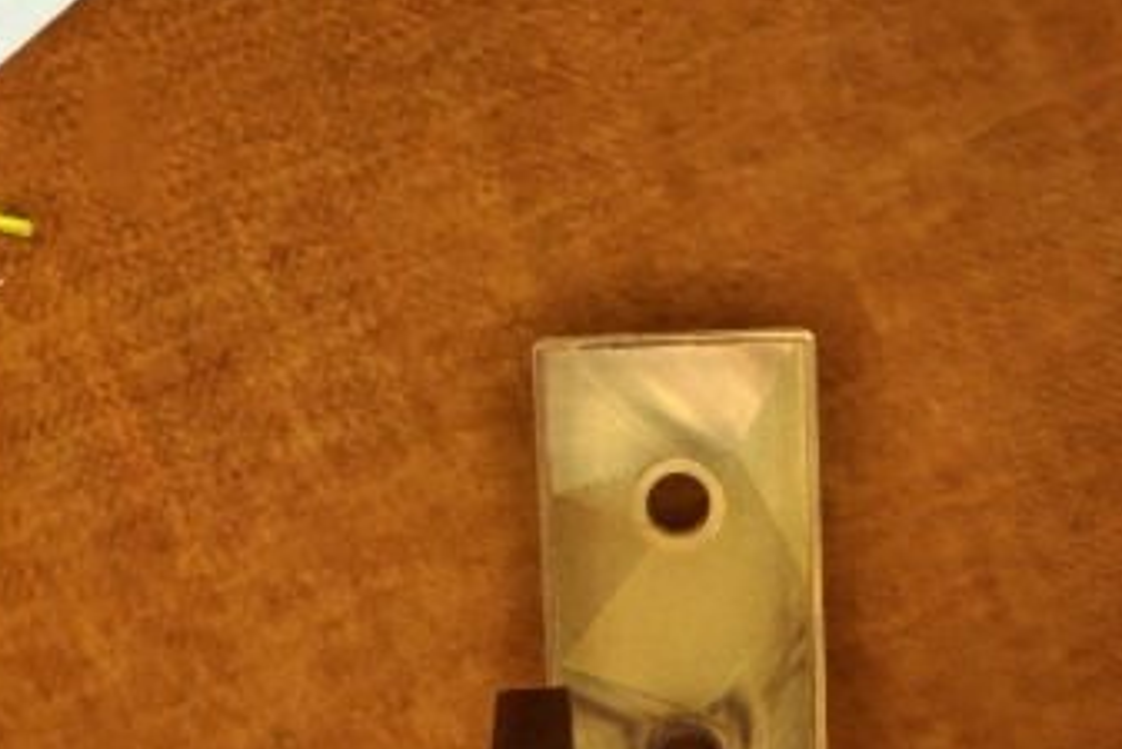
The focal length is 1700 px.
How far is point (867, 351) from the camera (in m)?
0.25
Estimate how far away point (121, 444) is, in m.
0.25
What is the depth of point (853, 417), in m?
0.25
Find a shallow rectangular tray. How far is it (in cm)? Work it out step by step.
Position in the image: (724, 640)
Edges: (543, 639), (821, 630)
Span in pixels = sqrt((821 - 543)^2 + (639 - 630)^2) = 278 px
Actual span ≈ 4.0 cm
Distance from the camera = focal length * actual span / span in pixels = 1700 * 4.0 / 278 = 24.5 cm
